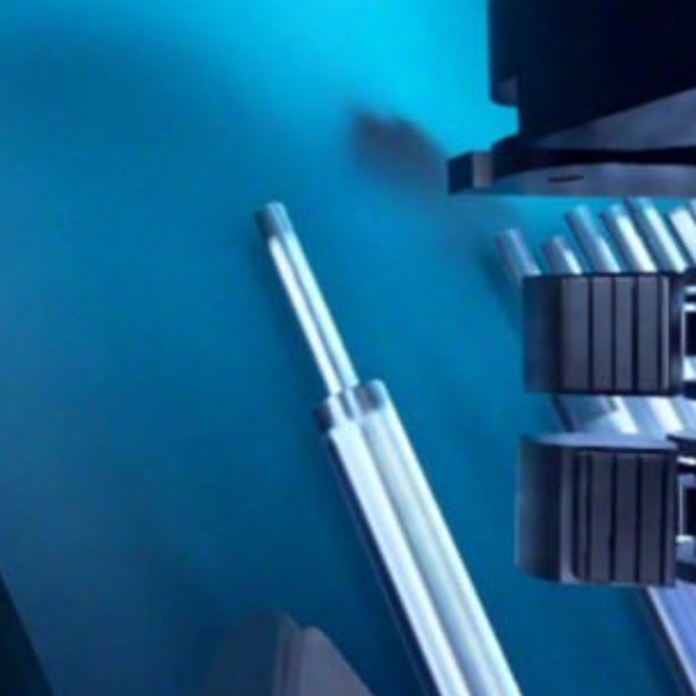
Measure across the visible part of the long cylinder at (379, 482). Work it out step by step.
Real size ≈ 1.5 cm
Endpoints: (345, 497), (418, 465)
Size in pixels = √((418 − 345)² + (497 − 465)²) = 80 px
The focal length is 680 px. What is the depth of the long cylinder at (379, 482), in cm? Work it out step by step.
Depth = focal length × real size / size in pixels = 680 × 1.5 / 80 = 12.8 cm
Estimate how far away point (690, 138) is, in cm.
5.1
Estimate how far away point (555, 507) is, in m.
0.11
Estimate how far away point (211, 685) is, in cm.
8.8
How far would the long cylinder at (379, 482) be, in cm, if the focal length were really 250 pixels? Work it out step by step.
Depth = focal length × real size / size in pixels = 250 × 1.5 / 80 = 4.7 cm
